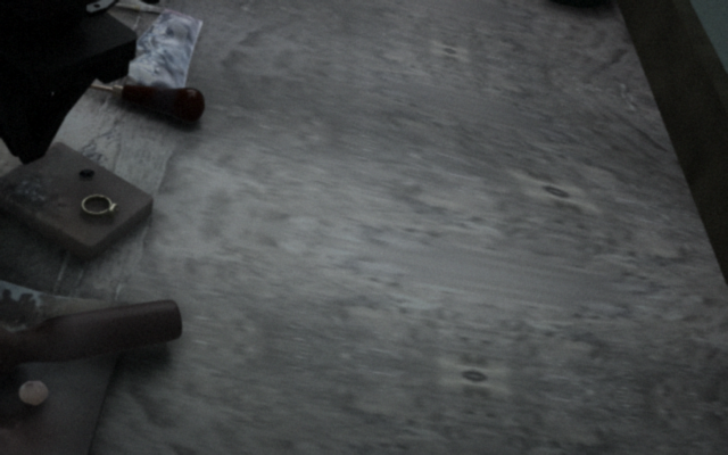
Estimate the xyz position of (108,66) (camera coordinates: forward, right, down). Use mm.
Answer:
(484, -136, -86)

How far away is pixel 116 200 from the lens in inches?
21.70

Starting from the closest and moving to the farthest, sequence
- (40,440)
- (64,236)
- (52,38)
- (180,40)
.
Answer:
(40,440)
(52,38)
(64,236)
(180,40)

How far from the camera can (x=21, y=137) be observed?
51.2 centimetres

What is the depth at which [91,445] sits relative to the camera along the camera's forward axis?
0.439 meters

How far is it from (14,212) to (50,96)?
72mm

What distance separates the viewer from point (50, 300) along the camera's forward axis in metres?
0.494

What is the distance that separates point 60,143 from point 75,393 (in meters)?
0.189

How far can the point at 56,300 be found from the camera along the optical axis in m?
0.495

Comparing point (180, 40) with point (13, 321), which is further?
point (180, 40)

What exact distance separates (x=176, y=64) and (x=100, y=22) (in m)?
0.207

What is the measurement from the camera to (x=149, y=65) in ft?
2.227

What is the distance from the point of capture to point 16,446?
42.6 centimetres

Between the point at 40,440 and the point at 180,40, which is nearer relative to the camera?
the point at 40,440

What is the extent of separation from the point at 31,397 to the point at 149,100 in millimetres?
262

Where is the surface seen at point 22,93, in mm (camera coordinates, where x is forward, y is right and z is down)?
(472, -177, -69)

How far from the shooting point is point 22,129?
0.506 m
